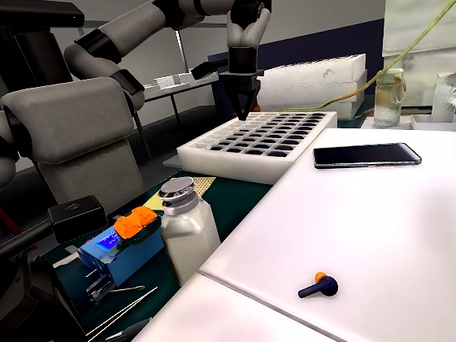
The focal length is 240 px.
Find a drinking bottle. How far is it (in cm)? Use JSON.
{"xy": [385, 109], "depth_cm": 65.2}
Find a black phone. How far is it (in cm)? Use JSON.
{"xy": [387, 151], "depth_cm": 42.0}
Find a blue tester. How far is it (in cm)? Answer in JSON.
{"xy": [115, 257], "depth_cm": 32.0}
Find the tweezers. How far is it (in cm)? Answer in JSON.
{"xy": [114, 318], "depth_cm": 28.0}
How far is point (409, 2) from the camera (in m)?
0.649
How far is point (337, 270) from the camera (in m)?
0.231
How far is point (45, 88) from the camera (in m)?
0.412
